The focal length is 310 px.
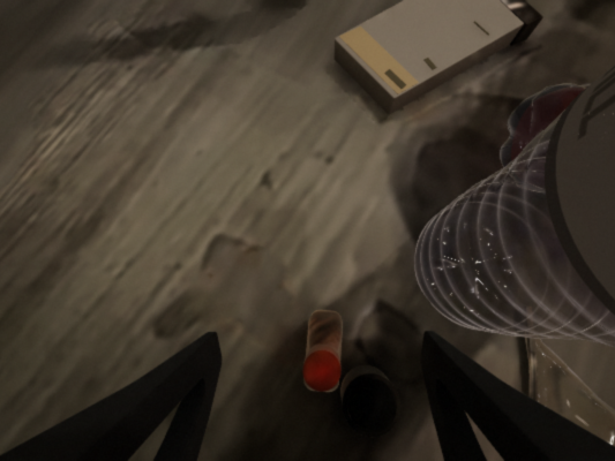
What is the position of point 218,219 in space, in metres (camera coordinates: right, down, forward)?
(-0.048, -0.006, 0.170)

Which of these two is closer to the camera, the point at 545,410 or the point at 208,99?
the point at 545,410

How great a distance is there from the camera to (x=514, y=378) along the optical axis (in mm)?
141

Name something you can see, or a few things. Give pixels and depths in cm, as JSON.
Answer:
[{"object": "small white carton", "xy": [473, 29], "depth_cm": 17.0}, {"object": "small black cap", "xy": [367, 412], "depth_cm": 12.8}]

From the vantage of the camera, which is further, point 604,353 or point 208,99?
point 208,99

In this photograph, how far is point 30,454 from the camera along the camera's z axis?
53 mm

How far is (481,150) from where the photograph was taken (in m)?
0.169

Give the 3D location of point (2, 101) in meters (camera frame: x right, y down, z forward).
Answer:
(-0.186, -0.079, 0.197)

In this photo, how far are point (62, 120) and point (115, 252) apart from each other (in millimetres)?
92

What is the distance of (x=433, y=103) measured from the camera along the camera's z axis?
7.01 inches

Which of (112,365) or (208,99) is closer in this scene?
(112,365)

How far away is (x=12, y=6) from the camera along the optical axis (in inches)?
8.45

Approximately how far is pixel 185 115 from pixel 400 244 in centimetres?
14.7

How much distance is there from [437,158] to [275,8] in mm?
145

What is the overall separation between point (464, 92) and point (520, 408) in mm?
176

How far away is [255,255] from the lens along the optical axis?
6.44 inches

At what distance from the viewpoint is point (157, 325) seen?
158 millimetres

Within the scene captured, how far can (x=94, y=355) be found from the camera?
0.157m
